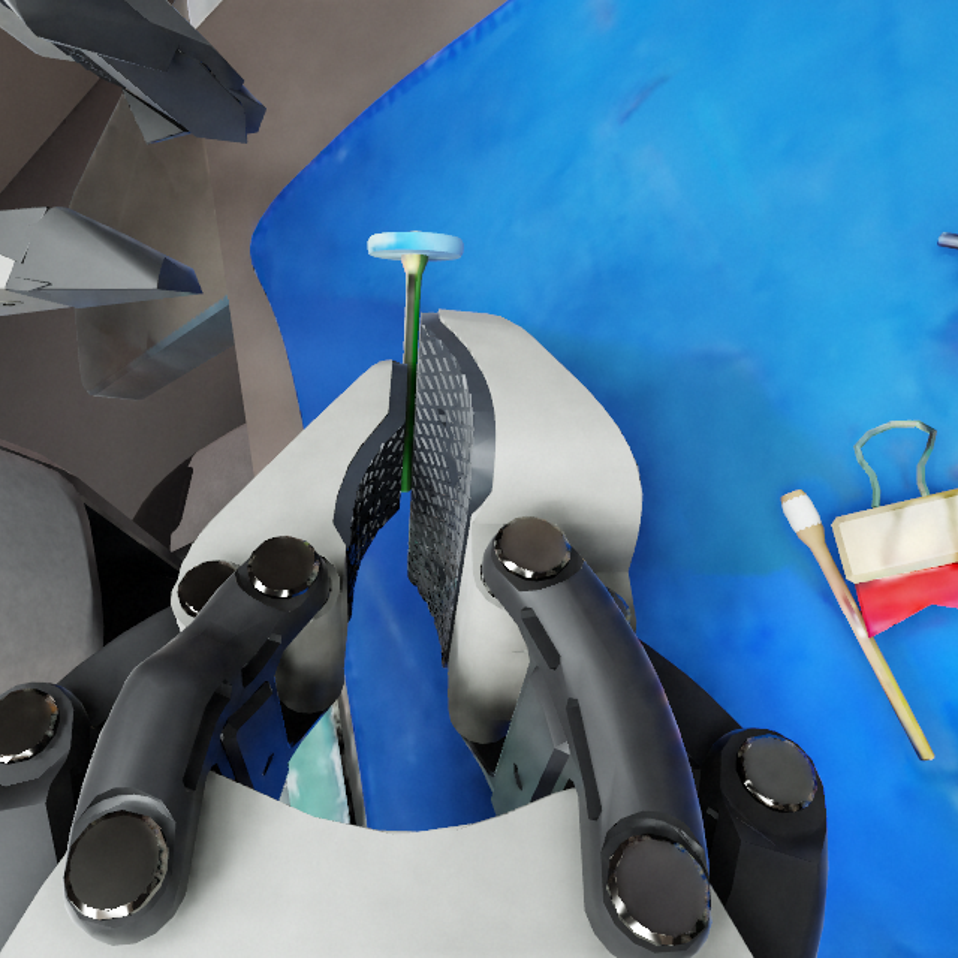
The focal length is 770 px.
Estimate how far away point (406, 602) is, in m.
0.192
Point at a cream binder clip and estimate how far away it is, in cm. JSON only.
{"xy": [925, 562], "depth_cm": 12.0}
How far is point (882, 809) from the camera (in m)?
0.126
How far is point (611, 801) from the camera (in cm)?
6.5
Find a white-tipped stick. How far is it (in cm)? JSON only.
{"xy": [804, 523], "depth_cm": 13.4}
